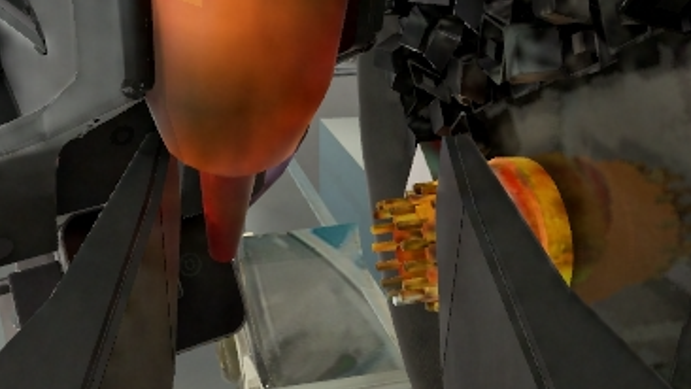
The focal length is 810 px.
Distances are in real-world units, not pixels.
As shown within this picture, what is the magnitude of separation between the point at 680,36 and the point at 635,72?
2.0cm

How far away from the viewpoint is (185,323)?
0.205 metres

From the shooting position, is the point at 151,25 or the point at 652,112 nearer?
the point at 151,25

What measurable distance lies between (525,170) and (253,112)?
0.669ft

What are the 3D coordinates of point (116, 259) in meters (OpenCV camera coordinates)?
(-0.021, 0.006, 0.074)

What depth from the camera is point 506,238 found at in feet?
0.257

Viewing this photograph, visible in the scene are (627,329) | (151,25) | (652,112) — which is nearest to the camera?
(151,25)

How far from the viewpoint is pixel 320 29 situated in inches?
2.62

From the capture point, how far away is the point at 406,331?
0.422 m

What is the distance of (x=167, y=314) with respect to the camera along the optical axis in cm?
8.9

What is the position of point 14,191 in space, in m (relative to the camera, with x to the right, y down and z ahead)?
(-0.060, 0.000, 0.143)

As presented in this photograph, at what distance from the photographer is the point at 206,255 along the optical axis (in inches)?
8.25

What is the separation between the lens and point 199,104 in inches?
2.68

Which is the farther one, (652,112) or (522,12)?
(522,12)

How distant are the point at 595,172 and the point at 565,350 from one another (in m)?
0.182

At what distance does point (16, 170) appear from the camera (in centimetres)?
13.3

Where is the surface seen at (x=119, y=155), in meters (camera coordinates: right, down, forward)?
(-0.050, -0.008, 0.175)

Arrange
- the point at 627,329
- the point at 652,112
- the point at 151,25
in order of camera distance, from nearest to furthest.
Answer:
1. the point at 151,25
2. the point at 652,112
3. the point at 627,329

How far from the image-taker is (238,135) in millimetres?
71

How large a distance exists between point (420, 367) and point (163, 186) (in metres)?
0.340

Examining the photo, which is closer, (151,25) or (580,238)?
(151,25)

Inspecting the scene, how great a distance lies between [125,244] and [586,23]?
7.22 inches

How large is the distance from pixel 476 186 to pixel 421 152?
9.76 inches
